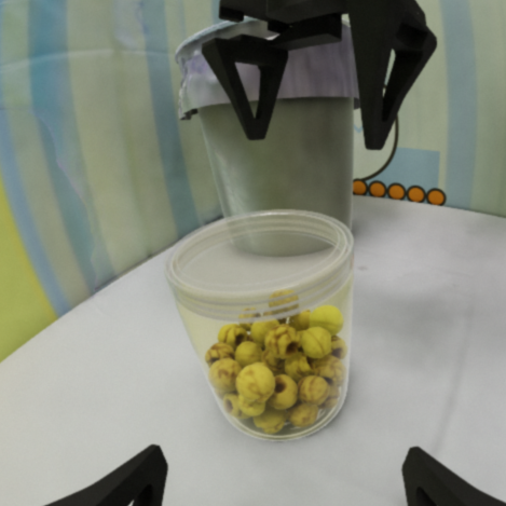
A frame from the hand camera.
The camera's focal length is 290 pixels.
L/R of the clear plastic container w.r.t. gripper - Left
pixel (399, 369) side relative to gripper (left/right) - Right
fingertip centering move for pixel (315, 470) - Right: 18 mm, down: 69 mm
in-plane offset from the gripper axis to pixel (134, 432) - Left: 115 mm, down: 75 mm
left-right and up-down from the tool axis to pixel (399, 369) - Right: 89 mm, down: 43 mm
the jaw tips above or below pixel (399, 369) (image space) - Below
